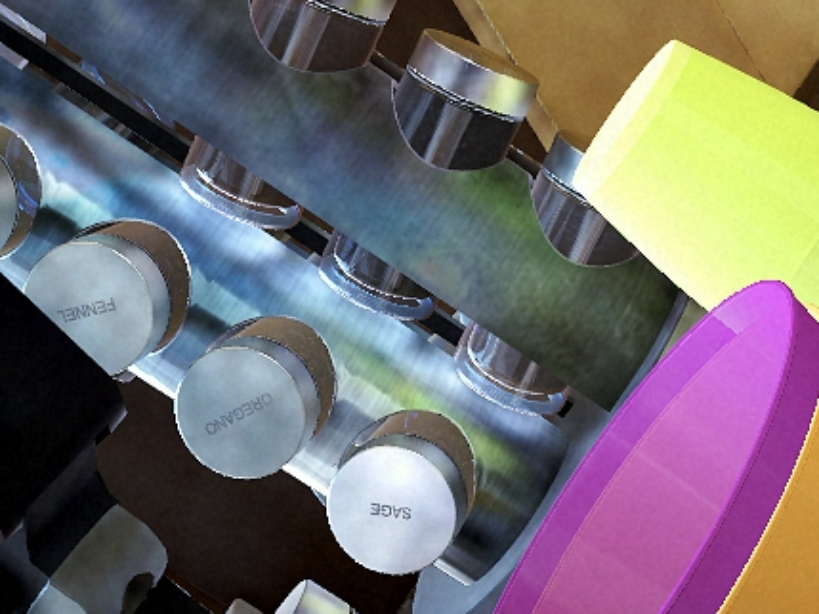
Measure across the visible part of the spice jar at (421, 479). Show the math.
True size: about 5.4 cm
Opposite edges: (347, 554), (463, 438)
Apparent size = sqrt((463 - 347)^2 + (554 - 438)^2) = 164 px
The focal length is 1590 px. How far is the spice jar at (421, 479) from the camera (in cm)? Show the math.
Distance from the camera = focal length * true size / apparent size = 1590 * 5.4 / 164 = 52.4 cm
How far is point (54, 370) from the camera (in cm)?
21.6
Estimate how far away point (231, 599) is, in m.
0.789
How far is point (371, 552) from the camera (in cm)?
51.2
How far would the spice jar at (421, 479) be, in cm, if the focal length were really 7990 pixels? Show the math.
Distance from the camera = focal length * true size / apparent size = 7990 * 5.4 / 164 = 263.1 cm
